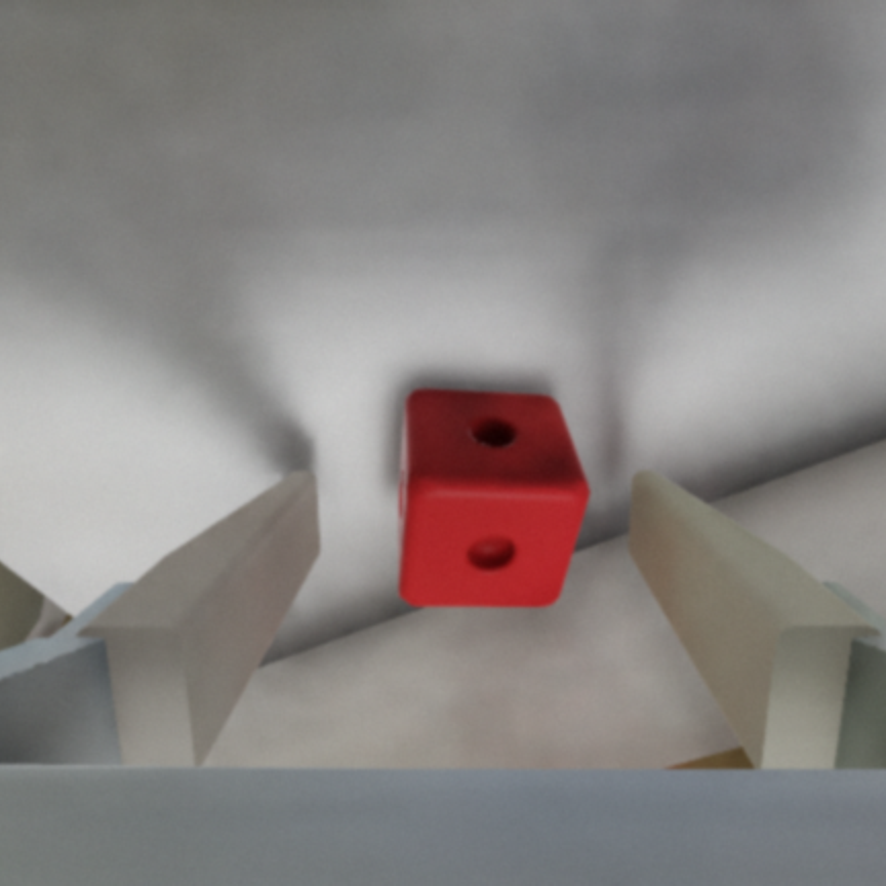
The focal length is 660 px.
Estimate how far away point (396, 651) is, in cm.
17.5
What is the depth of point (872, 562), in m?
0.139
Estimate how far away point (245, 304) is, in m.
0.127
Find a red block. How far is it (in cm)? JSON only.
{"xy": [524, 470], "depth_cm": 11.9}
